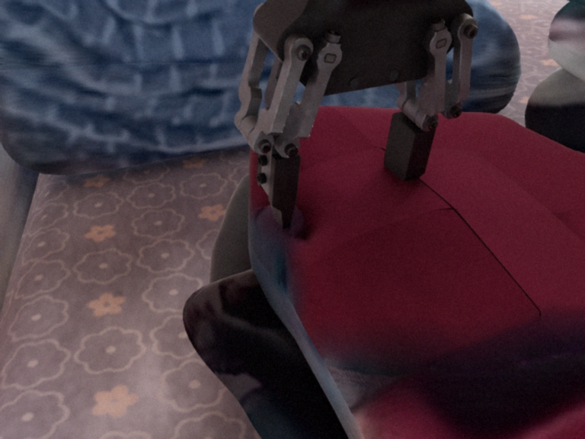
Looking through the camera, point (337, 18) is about 24.0cm away.
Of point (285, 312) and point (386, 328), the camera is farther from point (285, 312).
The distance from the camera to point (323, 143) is 35.1cm.
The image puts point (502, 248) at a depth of 28.8cm.
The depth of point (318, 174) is 33.0cm.
